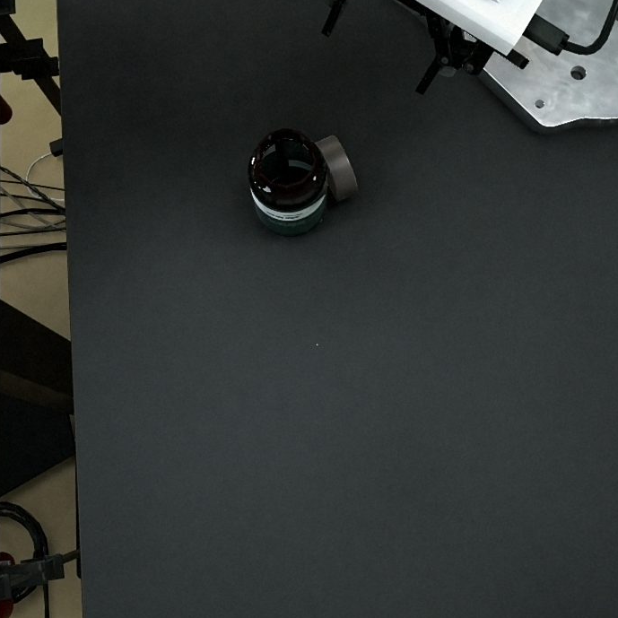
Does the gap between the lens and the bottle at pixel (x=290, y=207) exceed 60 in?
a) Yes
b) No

b

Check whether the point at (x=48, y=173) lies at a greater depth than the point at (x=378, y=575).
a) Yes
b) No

a

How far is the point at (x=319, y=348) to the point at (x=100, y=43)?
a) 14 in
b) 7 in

a

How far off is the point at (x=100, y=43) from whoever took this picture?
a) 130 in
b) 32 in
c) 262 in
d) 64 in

b

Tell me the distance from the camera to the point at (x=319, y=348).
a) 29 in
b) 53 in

a

